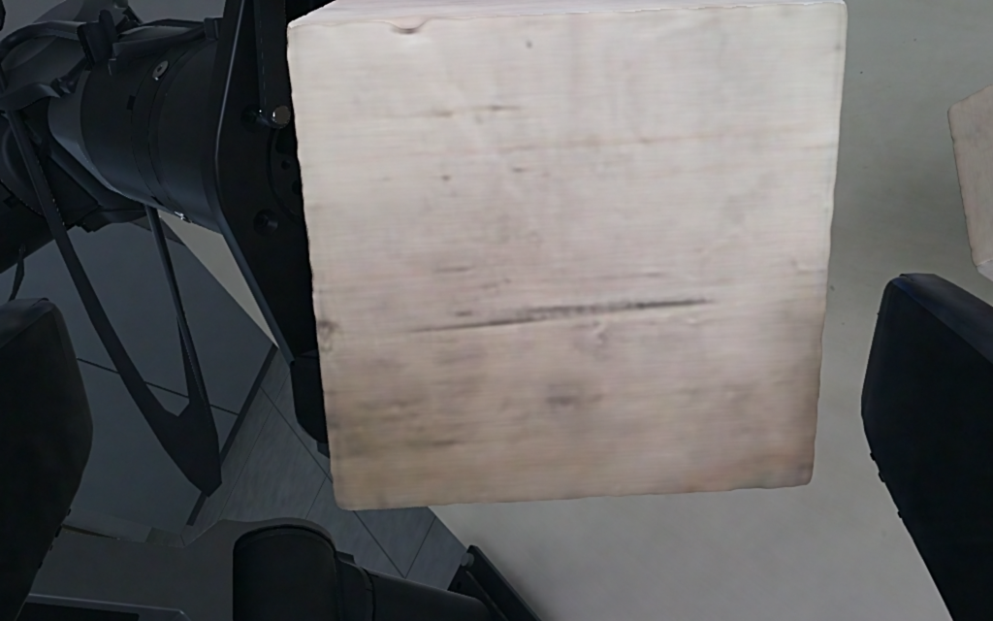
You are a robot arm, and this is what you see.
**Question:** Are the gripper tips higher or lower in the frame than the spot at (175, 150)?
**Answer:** Lower.

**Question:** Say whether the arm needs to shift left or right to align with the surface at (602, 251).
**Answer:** Right.

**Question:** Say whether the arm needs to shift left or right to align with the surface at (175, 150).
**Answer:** Left.

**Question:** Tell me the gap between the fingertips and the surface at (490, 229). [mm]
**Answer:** 30 millimeters.

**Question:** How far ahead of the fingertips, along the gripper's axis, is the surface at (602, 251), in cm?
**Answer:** 2.9 centimeters.

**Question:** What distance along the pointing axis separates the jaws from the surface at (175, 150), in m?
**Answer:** 0.135 meters.

